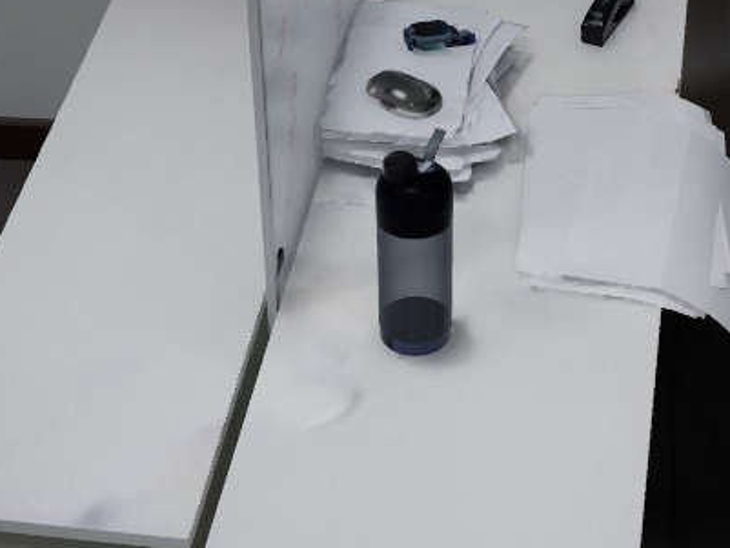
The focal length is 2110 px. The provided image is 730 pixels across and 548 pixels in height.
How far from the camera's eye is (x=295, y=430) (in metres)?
2.073

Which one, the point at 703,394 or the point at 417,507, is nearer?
the point at 417,507

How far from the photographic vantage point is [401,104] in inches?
93.76

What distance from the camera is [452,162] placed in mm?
2373

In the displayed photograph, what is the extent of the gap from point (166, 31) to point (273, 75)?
22.79 inches

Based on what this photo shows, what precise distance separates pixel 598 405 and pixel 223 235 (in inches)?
18.91

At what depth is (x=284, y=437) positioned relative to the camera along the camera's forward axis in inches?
81.30

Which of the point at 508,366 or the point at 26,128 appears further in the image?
the point at 26,128

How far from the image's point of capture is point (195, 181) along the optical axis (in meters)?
2.401

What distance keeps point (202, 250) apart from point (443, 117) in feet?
1.040

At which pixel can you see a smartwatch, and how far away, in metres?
(423, 31), 2.490 metres

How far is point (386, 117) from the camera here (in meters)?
2.386

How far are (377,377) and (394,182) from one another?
0.213 metres

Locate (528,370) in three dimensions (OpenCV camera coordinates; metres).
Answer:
(0.166, 0.098, 2.135)

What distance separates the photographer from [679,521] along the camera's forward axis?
9.620 ft

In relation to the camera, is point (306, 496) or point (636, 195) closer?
point (306, 496)

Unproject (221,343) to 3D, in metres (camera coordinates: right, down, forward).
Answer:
(-0.148, 0.071, 2.176)

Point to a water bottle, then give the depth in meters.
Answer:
(417, 301), 2.106 meters

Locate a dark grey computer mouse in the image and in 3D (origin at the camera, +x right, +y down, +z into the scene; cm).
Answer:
[395,97], at (3.5, -20.0, 238.8)

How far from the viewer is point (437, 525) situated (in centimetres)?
196.7
